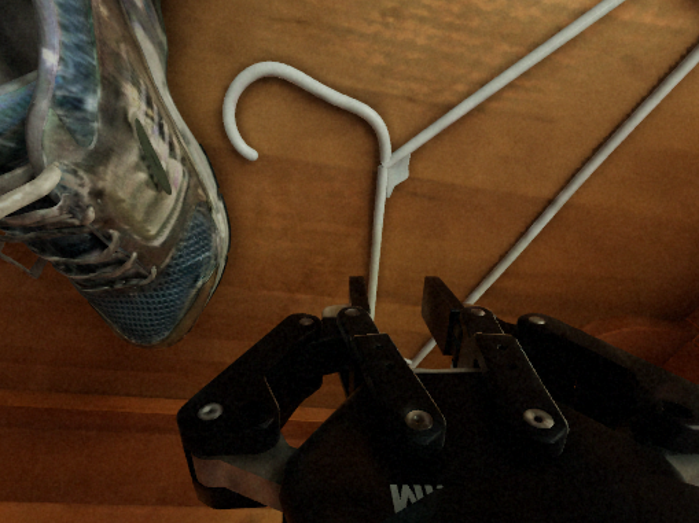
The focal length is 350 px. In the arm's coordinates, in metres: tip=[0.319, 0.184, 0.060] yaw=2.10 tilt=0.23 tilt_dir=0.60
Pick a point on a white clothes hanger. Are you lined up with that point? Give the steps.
White clothes hanger: at (394, 170)
Spot straight below the gripper: (368, 212)
Offset right in the picture ≈ 0.015 m
Offset up in the picture ≈ 0.032 m
Picture right, in the arm's axes = (cos(yaw), sin(yaw)) = (cos(2.10), sin(2.10)) = (-0.505, 0.863)
Picture up, in the arm's axes = (-sin(yaw), cos(yaw)) = (-0.863, -0.505)
Move = offset right × picture right + offset up × picture up = 0.015 × (-0.505, 0.863) + 0.032 × (-0.863, -0.505) = (-0.035, -0.003) m
Target = tip + move = (0.319, 0.184) + (-0.035, -0.003) = (0.284, 0.181) m
Distance to move = √((-0.035)² + (-0.003)²) = 0.035 m
Lined up (within 0.02 m)? 0.035 ≥ 0.02, so no
